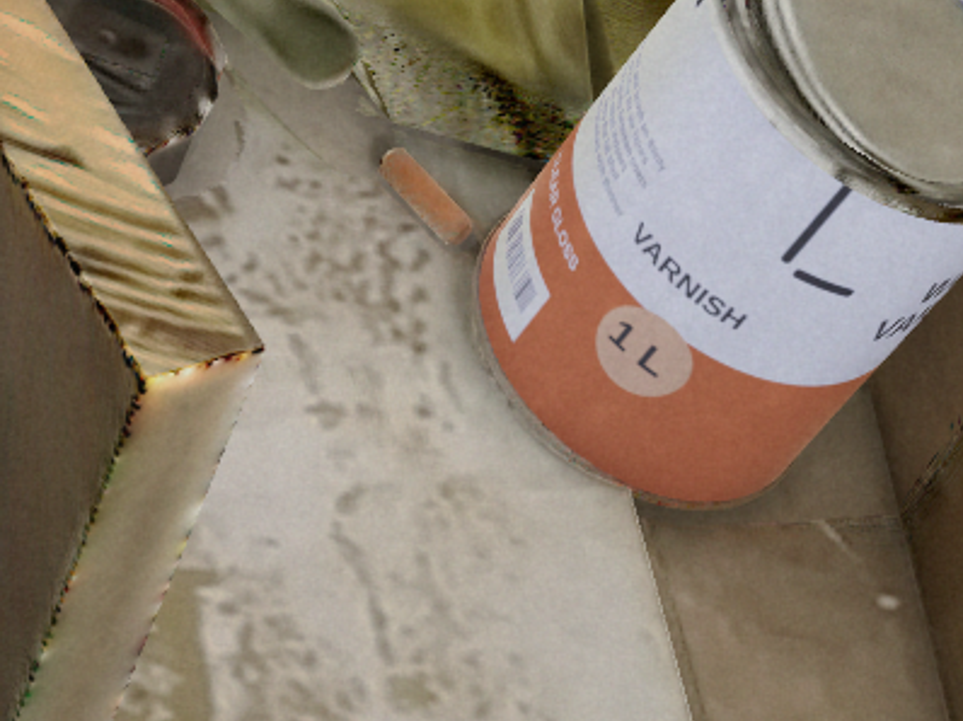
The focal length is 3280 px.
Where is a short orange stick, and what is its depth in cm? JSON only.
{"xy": [448, 231], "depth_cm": 92.2}
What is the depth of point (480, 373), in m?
0.902
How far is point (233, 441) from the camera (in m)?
0.854
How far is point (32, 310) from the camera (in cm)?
50.2
